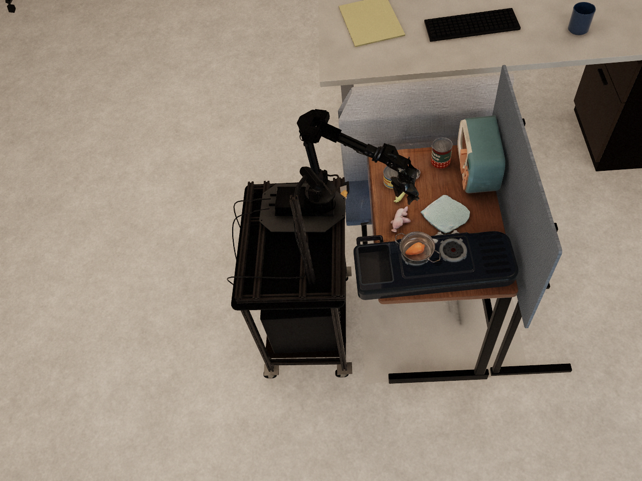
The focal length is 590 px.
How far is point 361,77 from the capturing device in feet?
7.480

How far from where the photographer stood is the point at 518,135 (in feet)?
5.438

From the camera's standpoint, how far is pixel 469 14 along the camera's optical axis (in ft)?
7.881

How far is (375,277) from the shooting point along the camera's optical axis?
175.4cm

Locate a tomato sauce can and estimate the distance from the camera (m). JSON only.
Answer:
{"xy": [440, 145], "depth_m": 1.930}

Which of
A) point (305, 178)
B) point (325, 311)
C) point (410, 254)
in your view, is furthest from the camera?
point (325, 311)

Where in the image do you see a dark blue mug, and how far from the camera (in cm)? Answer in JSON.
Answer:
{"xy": [584, 19], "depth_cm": 222.8}

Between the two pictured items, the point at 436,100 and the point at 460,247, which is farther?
the point at 436,100

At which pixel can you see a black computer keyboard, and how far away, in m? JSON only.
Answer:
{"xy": [493, 24], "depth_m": 2.350}

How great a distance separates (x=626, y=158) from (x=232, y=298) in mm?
1990

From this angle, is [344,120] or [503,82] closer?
[503,82]

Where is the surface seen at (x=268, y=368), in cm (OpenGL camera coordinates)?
(-20.5, -50.0, -230.3)

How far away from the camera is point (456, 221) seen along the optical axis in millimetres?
1841

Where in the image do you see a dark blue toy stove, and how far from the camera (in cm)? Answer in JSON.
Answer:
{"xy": [486, 266], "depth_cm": 170.0}

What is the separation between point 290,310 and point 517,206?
32.25 inches

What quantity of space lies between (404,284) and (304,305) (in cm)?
32.6

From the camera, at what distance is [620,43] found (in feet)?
7.366

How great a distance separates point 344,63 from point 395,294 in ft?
3.512

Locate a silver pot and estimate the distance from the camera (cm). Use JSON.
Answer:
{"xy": [415, 238], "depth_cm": 175.4}

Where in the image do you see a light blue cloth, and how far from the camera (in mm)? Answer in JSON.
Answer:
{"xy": [453, 216], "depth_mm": 1853}

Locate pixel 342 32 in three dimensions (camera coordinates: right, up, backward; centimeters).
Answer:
(8.8, 86.1, -244.1)

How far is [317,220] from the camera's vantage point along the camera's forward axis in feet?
6.321

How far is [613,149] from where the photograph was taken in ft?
8.806
